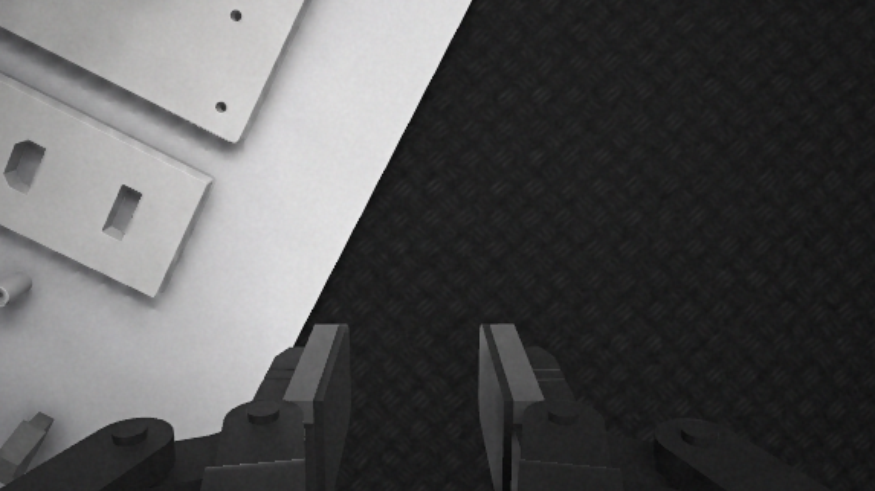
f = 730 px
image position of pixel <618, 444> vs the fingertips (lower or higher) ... lower
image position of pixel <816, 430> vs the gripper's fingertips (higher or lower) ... lower
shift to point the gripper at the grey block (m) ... left 0.143, down 0.077
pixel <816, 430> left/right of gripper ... right
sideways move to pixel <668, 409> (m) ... right 0.099
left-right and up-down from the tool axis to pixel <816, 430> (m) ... right 0.158, down 0.081
